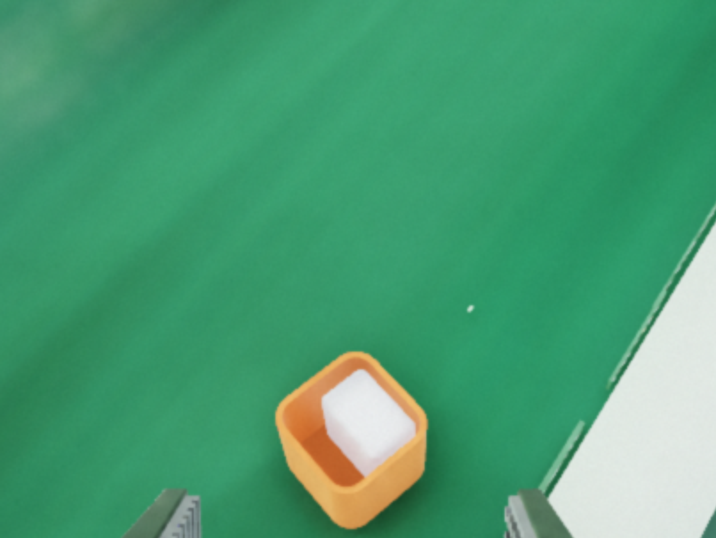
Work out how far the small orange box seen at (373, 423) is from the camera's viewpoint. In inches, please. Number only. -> 9.9
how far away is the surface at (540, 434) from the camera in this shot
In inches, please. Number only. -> 11.0
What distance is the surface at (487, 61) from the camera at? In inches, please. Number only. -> 14.3
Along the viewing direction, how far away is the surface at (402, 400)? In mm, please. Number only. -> 254
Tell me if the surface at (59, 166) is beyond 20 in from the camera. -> no
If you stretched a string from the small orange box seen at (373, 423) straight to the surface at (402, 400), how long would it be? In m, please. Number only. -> 0.010
